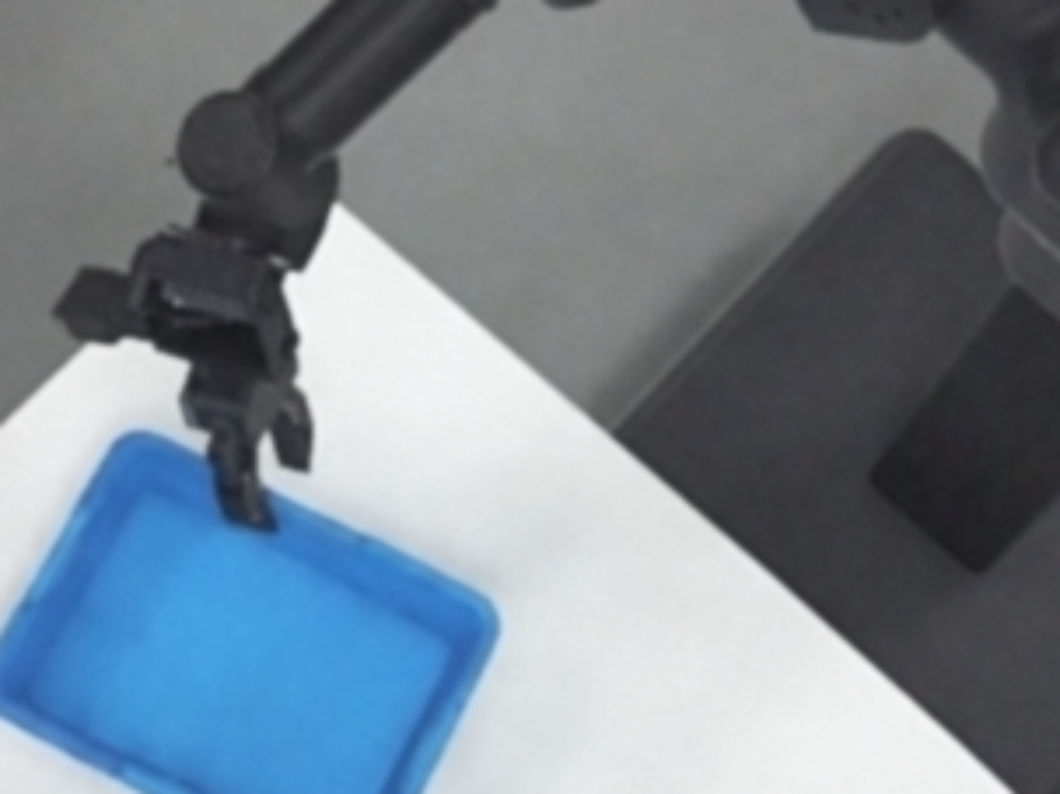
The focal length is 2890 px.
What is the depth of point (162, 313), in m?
1.941
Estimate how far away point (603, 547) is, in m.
2.215
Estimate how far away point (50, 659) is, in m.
2.139
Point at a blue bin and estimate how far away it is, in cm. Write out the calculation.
Position in the image: (285, 725)
Endpoints: (45, 558), (440, 756)
Span in the image = √((440 - 45)² + (756 - 558)²) = 442 px
Real span ≈ 31.9 cm
Distance from the camera = focal length × real span / span in the image = 2890 × 31.9 / 442 = 208.6 cm
